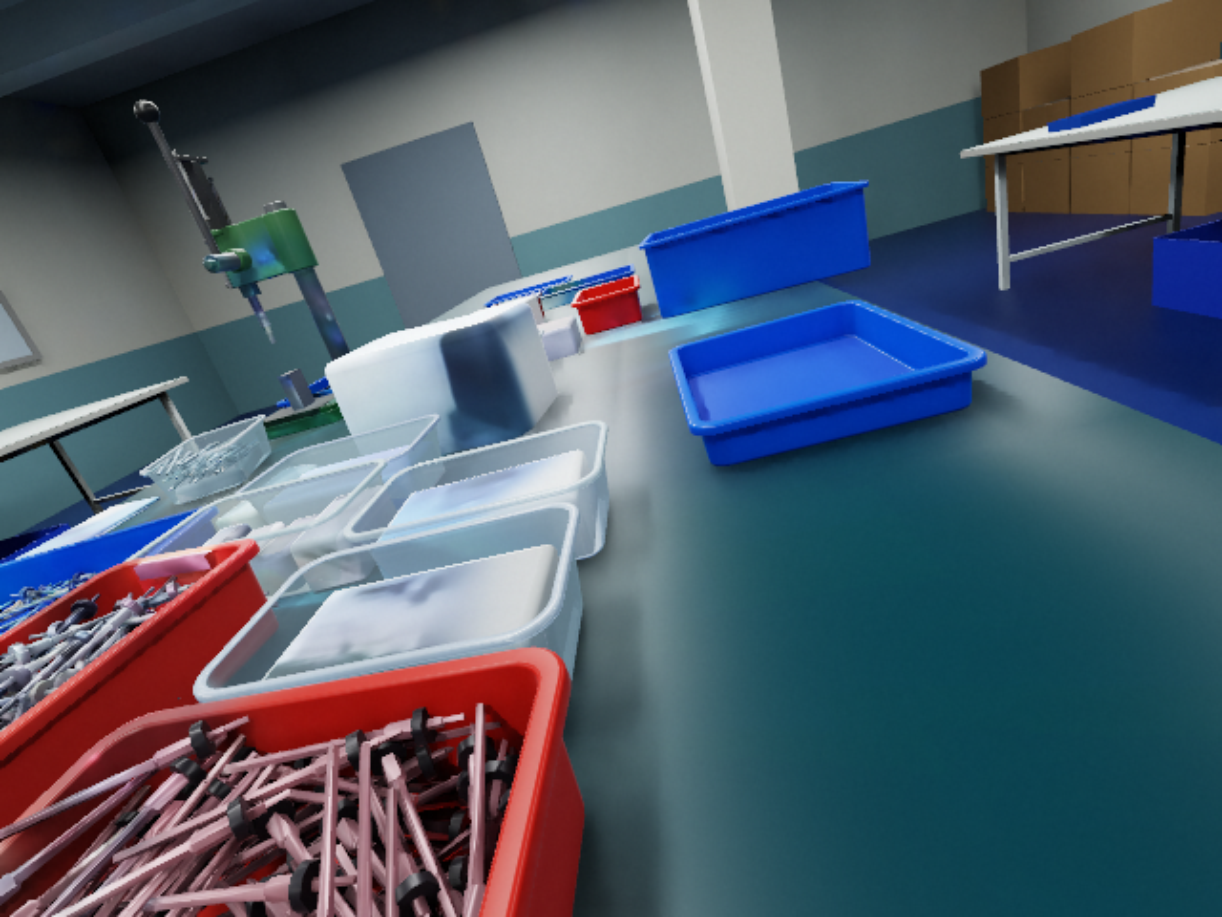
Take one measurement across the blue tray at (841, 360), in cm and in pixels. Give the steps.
Actual span ≈ 22.6 cm
Edges: (683, 408), (960, 341)
Apparent span = sqrt((960 - 683)^2 + (408 - 341)^2) = 285 px
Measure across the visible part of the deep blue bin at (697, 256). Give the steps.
Actual span ≈ 37.8 cm
Edges: (651, 278), (866, 220)
Apparent span = sqrt((866 - 651)^2 + (278 - 220)^2) = 223 px
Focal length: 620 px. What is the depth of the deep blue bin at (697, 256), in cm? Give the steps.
Depth = focal length * actual span / apparent span = 620 * 37.8 / 223 = 105.1 cm
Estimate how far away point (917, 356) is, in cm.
56.0
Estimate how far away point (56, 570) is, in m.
0.661
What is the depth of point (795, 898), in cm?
19.5
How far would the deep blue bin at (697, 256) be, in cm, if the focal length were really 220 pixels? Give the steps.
Depth = focal length * actual span / apparent span = 220 * 37.8 / 223 = 37.3 cm
